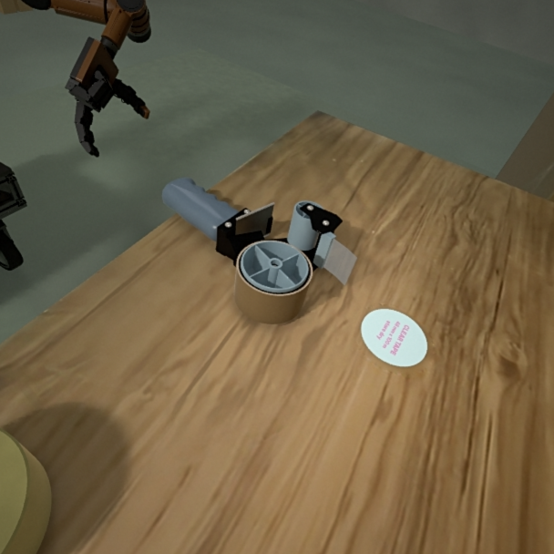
Operator: quick check: the spot at (15, 456) or the spot at (385, 342) closer to cam?
[A] the spot at (15, 456)
[B] the spot at (385, 342)
Robot: [A] the spot at (15, 456)
Operator: Now find how far the spot at (230, 232) is from the tape core seen at (254, 307).
[A] 10.8 centimetres
[B] 21.5 centimetres
Robot: [A] 10.8 centimetres
Operator: From the camera's point of view, is the tape core seen at (254, 307) more than 80 centimetres away?
[A] Yes
[B] No
Robot: [B] No
